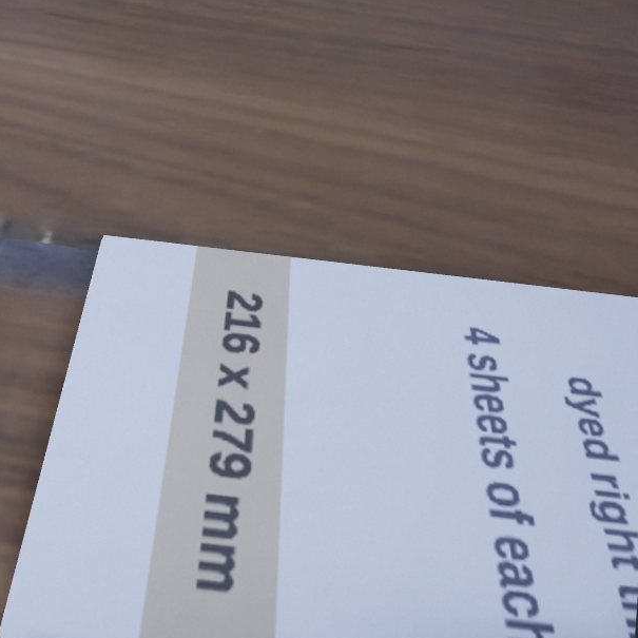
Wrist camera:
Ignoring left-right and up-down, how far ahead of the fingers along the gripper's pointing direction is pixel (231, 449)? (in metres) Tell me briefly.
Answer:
Still 0.054 m.
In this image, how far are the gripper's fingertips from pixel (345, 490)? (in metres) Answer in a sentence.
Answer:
It measures 0.052 m.
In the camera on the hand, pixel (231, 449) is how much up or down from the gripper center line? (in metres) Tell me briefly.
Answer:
About 0.004 m up.
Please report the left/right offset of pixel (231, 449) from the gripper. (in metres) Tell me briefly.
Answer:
Should be 0.007 m to the left.
